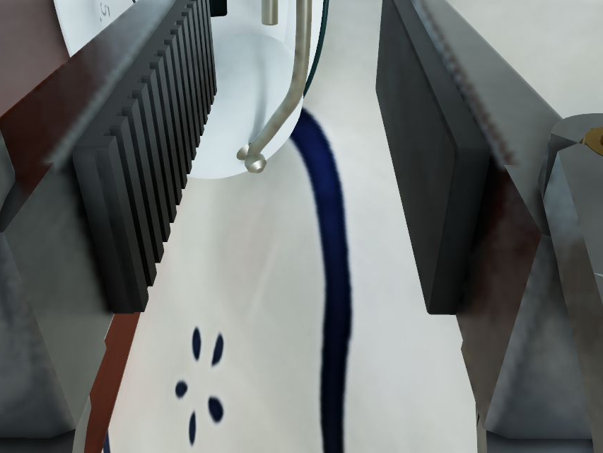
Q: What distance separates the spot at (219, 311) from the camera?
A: about 237 mm
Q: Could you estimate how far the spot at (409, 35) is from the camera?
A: about 77 mm
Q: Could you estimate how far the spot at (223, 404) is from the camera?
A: about 234 mm
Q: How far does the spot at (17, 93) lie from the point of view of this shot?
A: about 244 mm
